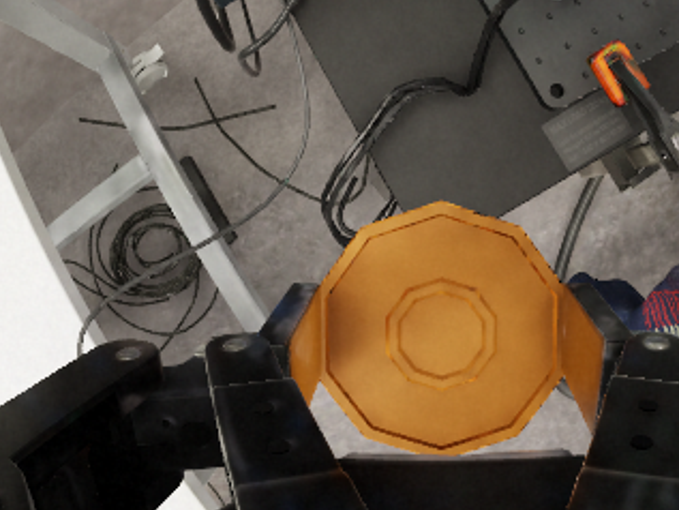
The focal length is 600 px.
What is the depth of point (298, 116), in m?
1.169
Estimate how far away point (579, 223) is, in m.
1.156
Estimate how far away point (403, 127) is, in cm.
43.0
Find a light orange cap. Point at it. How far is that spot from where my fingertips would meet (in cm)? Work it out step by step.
Where the fingertips would meet: pixel (441, 318), depth ≈ 14.6 cm
Light orange cap: pixel (435, 339), depth ≈ 14.0 cm
Forward = object depth − fingertip depth = 14.0 − 14.6 = -0.6 cm
Right of the fingertips ≈ -0.1 cm
Down from the fingertips ≈ 0.4 cm
Straight-line distance = √(forward² + right² + down²) = √((-0.6)² + (-0.1)² + 0.4²) = 0.7 cm
